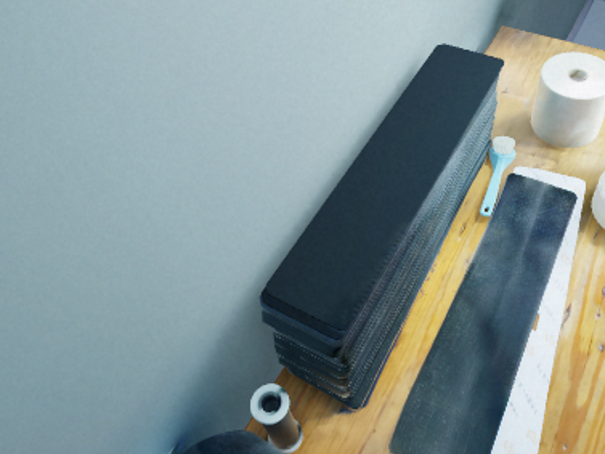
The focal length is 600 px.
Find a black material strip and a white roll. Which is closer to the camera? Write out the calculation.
Black material strip: pixel (440, 427), depth ≈ 67.3 cm
White roll: pixel (567, 76), depth ≈ 87.6 cm
Compare the depths: 67.3 < 87.6
Closer to the camera: black material strip
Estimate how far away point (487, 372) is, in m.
0.71
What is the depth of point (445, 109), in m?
0.78
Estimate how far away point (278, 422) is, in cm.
60.9
